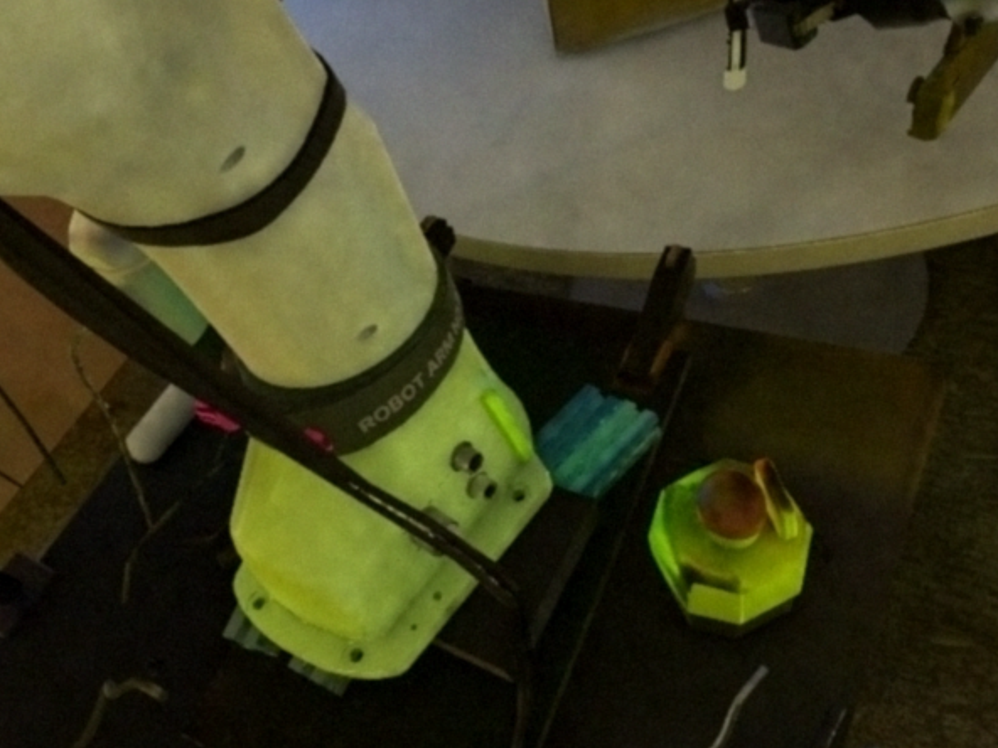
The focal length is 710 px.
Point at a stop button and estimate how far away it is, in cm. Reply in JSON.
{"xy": [751, 528], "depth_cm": 35.9}
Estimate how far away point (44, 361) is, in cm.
175.2
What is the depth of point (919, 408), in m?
0.469
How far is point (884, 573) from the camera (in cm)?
42.1
